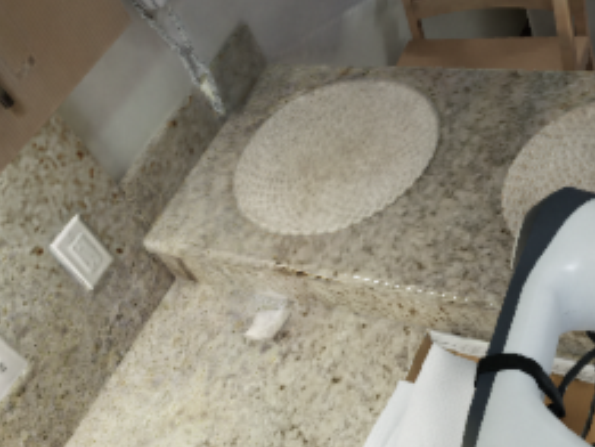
Relative to the camera, is the spot at pixel <238, 368> farther off than the white towels near <381, 445>? True or false?
=> True
Who's closer to the camera, the spot at pixel <445, 254> or the spot at pixel <131, 270>?
=> The spot at pixel <445, 254>
From the camera, how far is the round placemat near <379, 158> in m? A rough figure will do.
=> 1.5m
What's the z-distance of the spot at pixel <420, 306> from the camera in m? A rough figure will do.
=> 1.3m
Answer this for the image: the spot at pixel <49, 256> closer to the camera than the spot at pixel <445, 21>? True or false?
=> True
Measure how far the spot at pixel <204, 231> and the white towels near <381, 445> are from each other. In m, please. A rough figure will do.
=> 0.5m
